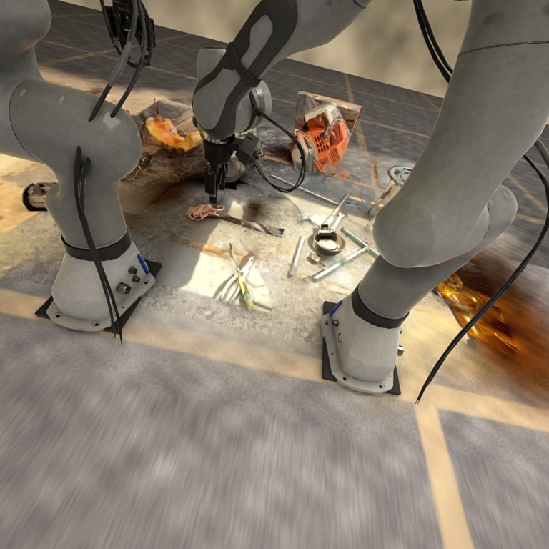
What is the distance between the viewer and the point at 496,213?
1.122ft

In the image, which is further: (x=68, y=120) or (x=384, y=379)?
(x=384, y=379)

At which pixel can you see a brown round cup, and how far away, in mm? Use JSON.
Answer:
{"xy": [322, 243], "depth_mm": 798}

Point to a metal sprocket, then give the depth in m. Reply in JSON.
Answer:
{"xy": [394, 171], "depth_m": 0.859}

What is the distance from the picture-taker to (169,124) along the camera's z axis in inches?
42.34

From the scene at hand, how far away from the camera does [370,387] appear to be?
52.5 centimetres

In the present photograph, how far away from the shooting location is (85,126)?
0.32 meters

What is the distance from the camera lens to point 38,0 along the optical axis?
0.27m

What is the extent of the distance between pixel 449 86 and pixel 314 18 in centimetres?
21.0

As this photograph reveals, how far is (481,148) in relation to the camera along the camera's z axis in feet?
0.92

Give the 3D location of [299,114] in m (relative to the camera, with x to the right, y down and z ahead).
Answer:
(0.118, -0.743, 1.154)

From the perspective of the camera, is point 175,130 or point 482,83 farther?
point 175,130

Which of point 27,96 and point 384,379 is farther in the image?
point 384,379

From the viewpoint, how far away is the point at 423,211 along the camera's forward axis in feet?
0.98

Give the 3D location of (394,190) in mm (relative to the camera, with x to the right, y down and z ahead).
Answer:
(390, -274, 812)

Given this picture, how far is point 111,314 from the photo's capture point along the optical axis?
464 millimetres

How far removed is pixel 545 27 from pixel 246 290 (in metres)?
0.57

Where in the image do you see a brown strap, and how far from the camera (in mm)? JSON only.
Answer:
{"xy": [199, 211], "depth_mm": 811}

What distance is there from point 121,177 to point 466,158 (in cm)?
47.6

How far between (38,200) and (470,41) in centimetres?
97.2
